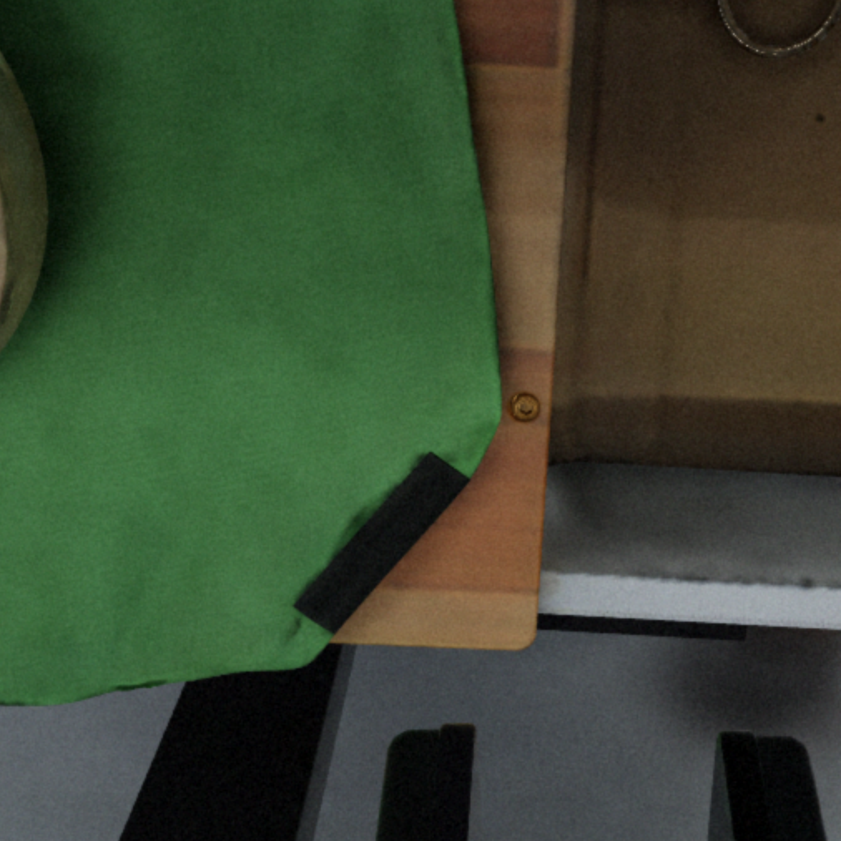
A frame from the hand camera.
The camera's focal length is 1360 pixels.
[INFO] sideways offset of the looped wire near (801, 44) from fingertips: right by 6 cm
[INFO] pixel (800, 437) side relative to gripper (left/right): right
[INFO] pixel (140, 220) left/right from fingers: left by 9 cm
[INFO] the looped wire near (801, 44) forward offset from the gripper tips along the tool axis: 28 cm
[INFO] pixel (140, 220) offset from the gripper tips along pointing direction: 18 cm
